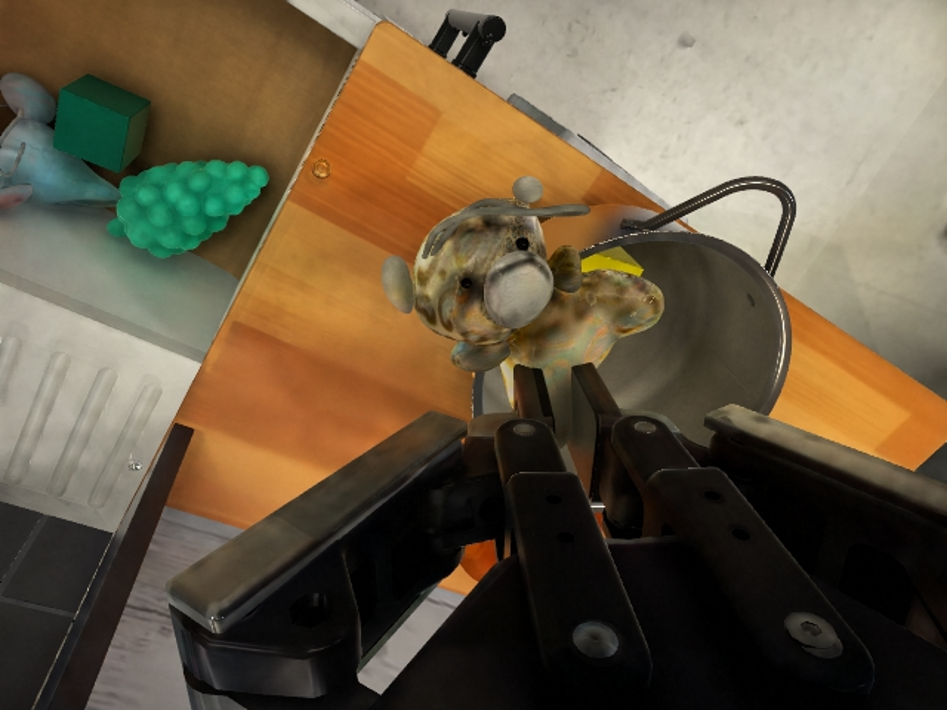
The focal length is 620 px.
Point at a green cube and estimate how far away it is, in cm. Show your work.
Location: (114, 123)
Opposite edges: (84, 159), (113, 85)
Apparent size = sqrt((113 - 84)**2 + (159 - 85)**2) = 79 px
Physical size ~ 3.9 cm
Distance = focal length * physical size / apparent size = 620 * 3.9 / 79 = 30.6 cm
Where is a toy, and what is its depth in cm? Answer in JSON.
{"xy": [490, 287], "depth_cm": 13.6}
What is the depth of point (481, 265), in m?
0.142
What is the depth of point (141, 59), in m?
0.297
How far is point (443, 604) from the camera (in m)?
0.364
